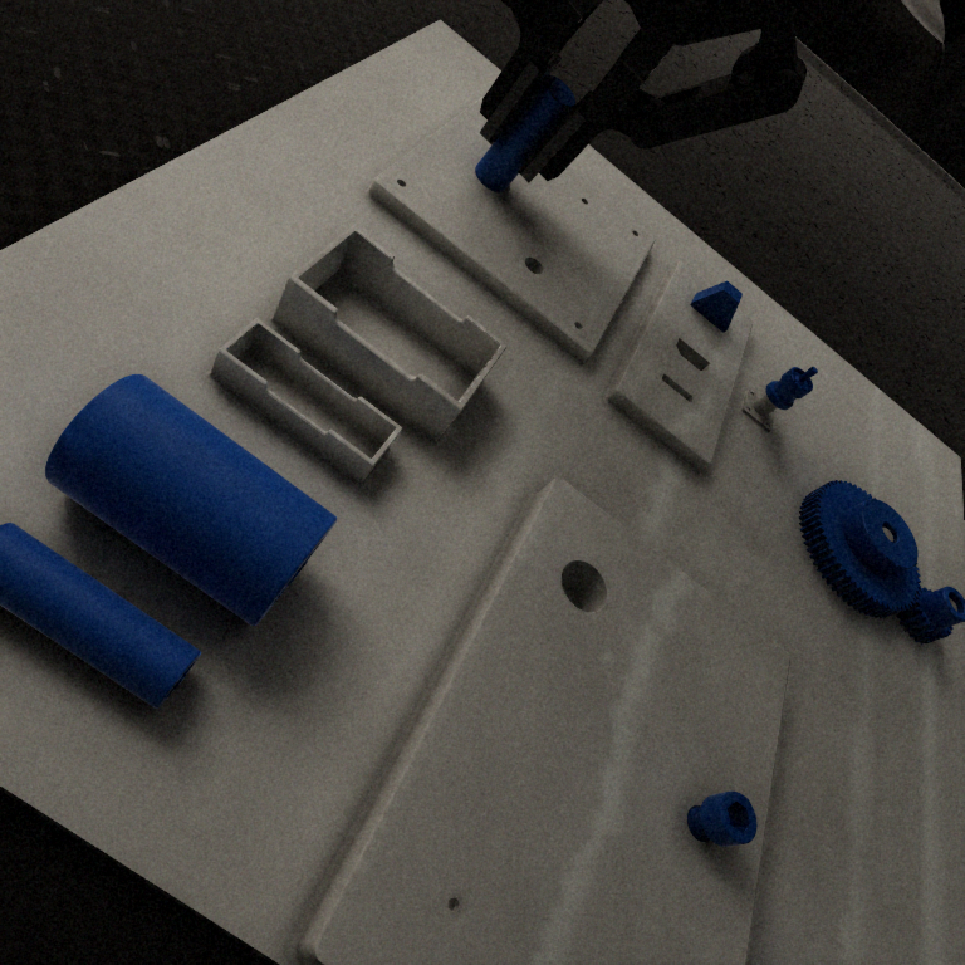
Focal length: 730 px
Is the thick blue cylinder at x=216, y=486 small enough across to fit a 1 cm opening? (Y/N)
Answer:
N
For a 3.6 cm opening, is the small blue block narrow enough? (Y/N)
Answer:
Y
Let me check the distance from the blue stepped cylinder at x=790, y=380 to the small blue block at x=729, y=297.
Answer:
about 4.8 cm
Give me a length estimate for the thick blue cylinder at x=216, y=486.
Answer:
about 5.8 cm
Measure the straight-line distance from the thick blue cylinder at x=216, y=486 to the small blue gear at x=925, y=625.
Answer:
about 29.7 cm
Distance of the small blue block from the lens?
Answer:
about 33.9 cm
